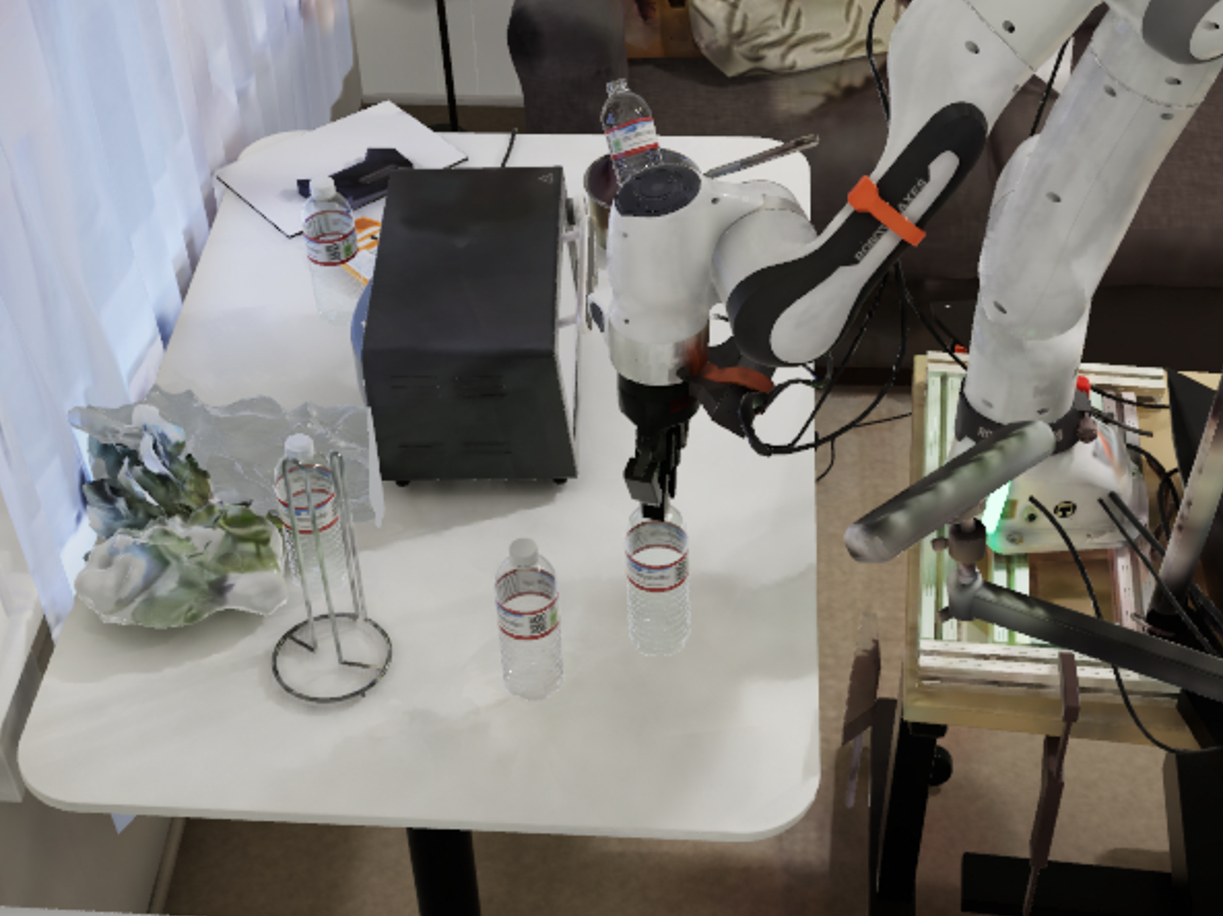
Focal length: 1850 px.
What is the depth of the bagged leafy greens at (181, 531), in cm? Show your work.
True size ≈ 22.0 cm
Endpoints: (181, 427), (181, 625)
Size in pixels = 625 − 427 = 198 px
Distance from the camera = focal length × true size / size in pixels = 1850 × 22.0 / 198 = 205.6 cm
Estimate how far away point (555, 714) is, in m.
1.862
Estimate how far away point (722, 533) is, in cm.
203.8
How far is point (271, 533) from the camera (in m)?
1.939
